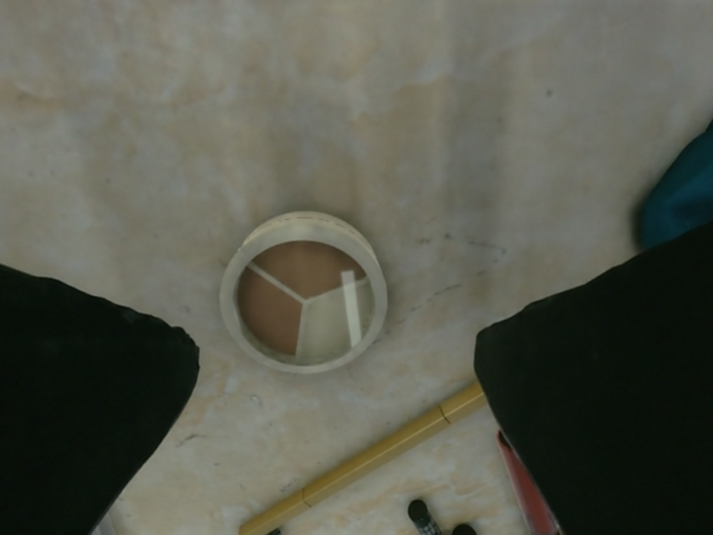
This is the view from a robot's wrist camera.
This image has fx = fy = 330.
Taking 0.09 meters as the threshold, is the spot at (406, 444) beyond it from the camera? Yes.
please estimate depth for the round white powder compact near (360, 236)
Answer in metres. About 0.104 meters.
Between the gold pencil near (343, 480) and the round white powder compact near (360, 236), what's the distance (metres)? About 0.110 meters.
